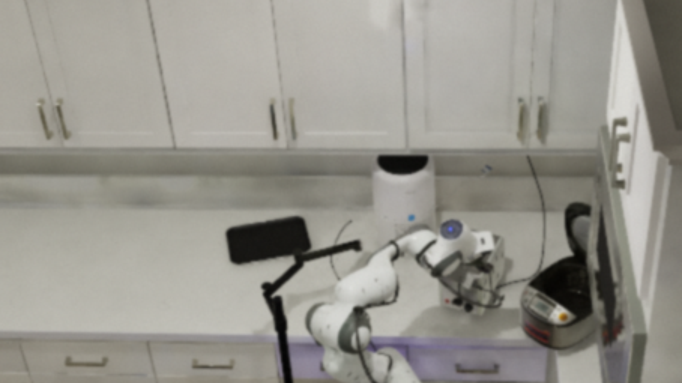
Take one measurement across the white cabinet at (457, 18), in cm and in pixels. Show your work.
Actual size ≈ 38.5 cm
Opposite edges: (404, 18), (533, 18)
Size in the image = 533 - 404 = 129 px
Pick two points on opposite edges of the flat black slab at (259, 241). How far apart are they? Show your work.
Actual size ≈ 30.6 cm
Opposite edges: (227, 247), (309, 233)
Size in the image = sqrt((309 - 227)^2 + (247 - 233)^2) = 83 px
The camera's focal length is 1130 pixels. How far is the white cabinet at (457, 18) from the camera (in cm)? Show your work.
Depth = focal length * actual size / size in the image = 1130 * 38.5 / 129 = 337.2 cm
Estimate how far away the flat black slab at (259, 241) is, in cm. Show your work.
Depth = focal length * actual size / size in the image = 1130 * 30.6 / 83 = 416.6 cm
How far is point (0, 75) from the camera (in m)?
3.638
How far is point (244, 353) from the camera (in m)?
3.884
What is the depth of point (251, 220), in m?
4.273
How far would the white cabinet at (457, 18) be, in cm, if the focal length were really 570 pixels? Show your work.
Depth = focal length * actual size / size in the image = 570 * 38.5 / 129 = 170.1 cm
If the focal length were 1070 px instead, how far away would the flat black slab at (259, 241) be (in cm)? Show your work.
Depth = focal length * actual size / size in the image = 1070 * 30.6 / 83 = 394.5 cm
